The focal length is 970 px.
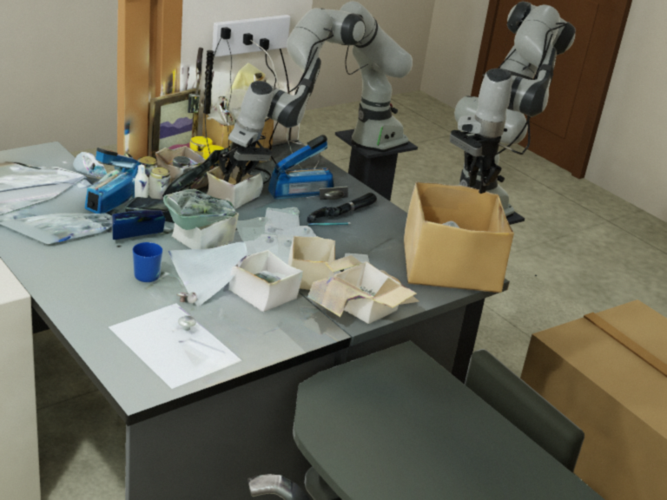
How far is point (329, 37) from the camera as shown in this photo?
123.98 inches

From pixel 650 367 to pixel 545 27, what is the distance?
124.9cm

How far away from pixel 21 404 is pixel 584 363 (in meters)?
1.836

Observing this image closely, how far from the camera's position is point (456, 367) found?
363.0 centimetres

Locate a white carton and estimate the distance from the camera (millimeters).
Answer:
[282, 294], 2701 millimeters

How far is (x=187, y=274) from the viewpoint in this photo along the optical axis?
2797 mm

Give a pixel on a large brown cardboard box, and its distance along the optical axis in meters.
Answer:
[428,246], 2.833 meters

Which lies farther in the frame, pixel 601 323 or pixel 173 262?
pixel 601 323

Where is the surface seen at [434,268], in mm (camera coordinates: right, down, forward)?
(298, 55, 2870)

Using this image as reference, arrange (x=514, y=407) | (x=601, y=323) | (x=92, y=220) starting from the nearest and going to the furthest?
(x=514, y=407) → (x=92, y=220) → (x=601, y=323)

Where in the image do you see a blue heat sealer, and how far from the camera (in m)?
[102, 202], 3.027 m

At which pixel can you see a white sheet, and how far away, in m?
[146,334], 2.529 m

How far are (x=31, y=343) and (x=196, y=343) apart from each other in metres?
0.502

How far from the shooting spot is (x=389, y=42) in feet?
11.396

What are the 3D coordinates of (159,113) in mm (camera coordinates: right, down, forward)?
(-575, -451, 3214)

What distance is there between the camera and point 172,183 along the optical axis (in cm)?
314.8

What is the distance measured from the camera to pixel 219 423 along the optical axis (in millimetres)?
2508

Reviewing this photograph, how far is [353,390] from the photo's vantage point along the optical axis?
2.544 meters

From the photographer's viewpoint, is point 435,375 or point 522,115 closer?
point 435,375

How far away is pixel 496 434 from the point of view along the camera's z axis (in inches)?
96.69

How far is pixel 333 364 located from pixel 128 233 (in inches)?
28.73
